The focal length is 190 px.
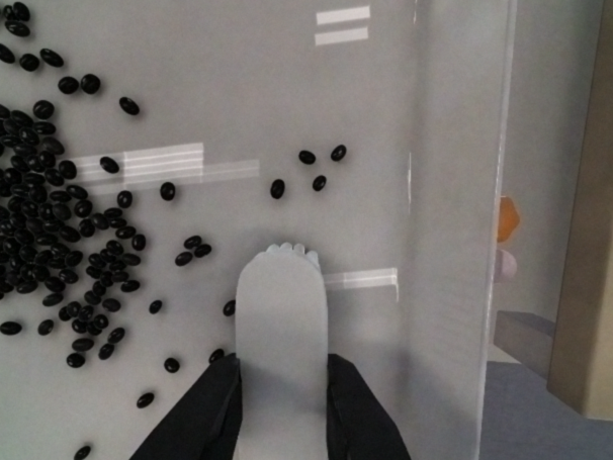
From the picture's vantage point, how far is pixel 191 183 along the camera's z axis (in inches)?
3.68

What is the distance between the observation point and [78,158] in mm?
91

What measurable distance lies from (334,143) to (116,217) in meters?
0.116

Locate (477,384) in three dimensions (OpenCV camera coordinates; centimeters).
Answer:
(6.0, 5.4, 7.0)

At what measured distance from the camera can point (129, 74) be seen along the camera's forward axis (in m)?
0.089

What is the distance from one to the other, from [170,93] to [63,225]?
0.086m

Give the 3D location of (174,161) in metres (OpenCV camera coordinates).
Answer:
(-0.067, -0.035, 0.093)

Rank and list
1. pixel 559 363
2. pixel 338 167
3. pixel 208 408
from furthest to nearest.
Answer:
pixel 559 363, pixel 338 167, pixel 208 408

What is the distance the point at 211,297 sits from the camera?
0.323ft

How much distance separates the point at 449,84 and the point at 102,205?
6.72 inches

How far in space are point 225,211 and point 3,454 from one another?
18.5 centimetres

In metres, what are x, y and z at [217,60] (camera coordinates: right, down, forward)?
(-0.044, -0.084, 0.089)

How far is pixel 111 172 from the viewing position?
0.089 m

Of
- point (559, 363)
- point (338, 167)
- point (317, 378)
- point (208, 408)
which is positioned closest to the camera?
point (208, 408)

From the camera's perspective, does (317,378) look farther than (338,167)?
No

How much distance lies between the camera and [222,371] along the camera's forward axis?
67mm

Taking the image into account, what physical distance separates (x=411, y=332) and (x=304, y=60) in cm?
14.2

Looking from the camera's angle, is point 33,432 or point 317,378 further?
point 33,432

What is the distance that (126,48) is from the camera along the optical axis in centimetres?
8.8

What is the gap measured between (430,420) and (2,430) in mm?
225

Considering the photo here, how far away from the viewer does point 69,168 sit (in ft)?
0.288

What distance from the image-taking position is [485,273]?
68 millimetres
